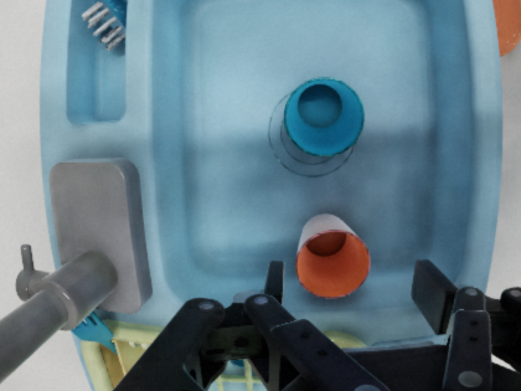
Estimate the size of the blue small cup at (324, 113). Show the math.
Physical size: about 4.1 cm
Edges: (324, 76), (324, 157)
Apparent size = 157 - 76 = 81 px
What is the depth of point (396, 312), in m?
0.17
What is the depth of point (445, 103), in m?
0.19
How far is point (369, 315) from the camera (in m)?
0.17
